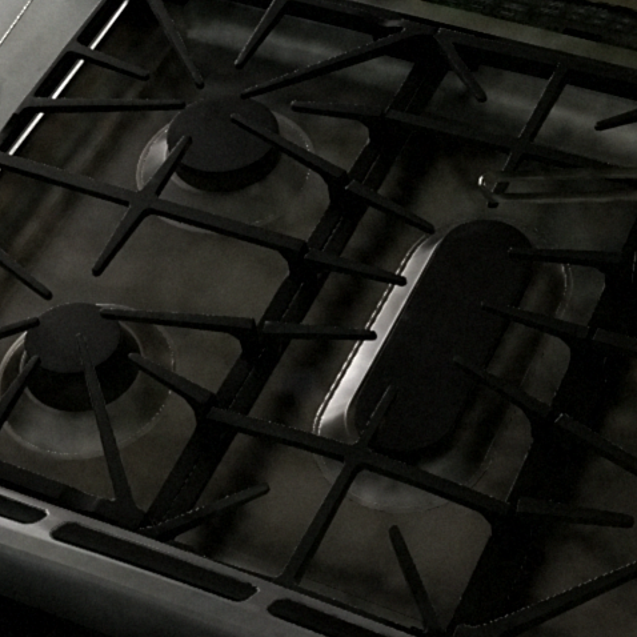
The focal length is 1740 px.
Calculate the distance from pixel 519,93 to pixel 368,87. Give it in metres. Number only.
0.13
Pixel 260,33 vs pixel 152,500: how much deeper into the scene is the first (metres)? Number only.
0.19
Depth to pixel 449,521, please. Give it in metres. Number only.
1.17
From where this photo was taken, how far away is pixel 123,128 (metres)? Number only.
1.44
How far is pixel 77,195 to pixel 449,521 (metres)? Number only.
0.43
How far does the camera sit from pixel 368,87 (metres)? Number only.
1.45
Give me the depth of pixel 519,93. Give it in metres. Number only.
1.41
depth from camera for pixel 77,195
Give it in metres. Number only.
1.40
